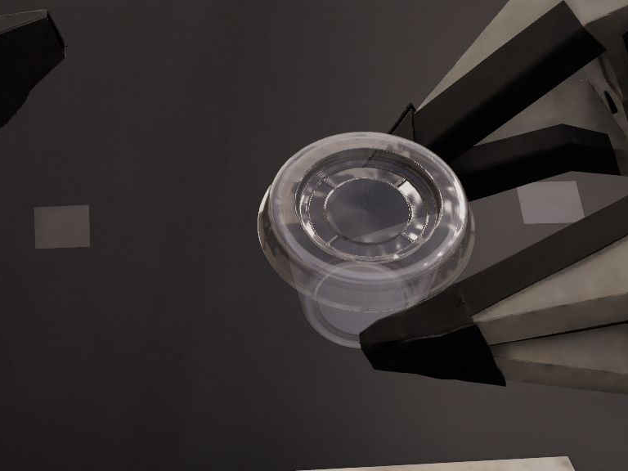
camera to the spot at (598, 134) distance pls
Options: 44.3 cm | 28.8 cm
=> 44.3 cm
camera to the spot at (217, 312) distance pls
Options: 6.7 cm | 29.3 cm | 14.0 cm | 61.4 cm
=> 61.4 cm
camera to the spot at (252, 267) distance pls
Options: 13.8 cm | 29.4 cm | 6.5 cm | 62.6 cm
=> 62.6 cm
